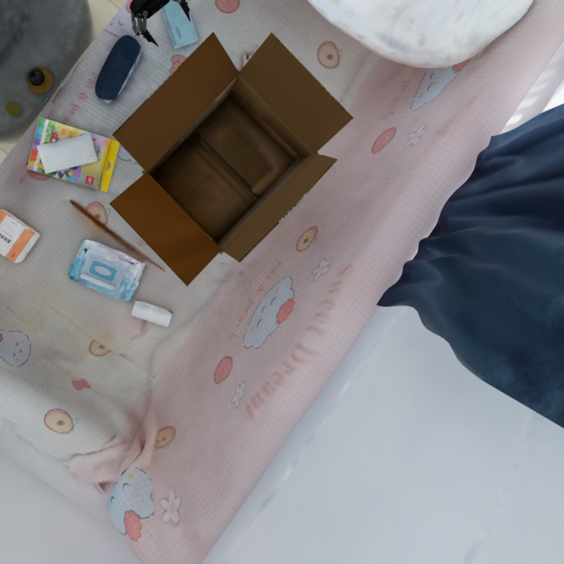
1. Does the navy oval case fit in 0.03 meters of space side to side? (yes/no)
no
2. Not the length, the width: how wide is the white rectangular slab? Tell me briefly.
0.07 meters, roughly.
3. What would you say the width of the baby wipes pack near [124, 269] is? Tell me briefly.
Probably around 0.11 meters.
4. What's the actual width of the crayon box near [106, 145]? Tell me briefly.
Best guess: 0.13 meters.
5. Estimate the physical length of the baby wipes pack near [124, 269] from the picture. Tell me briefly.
Estimated 0.17 meters.
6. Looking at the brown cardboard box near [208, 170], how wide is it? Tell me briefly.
I'd put it at 0.47 meters.
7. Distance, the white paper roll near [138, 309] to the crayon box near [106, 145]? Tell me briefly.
approx 0.41 meters
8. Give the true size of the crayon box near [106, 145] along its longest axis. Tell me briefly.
I'd guess 0.20 meters.
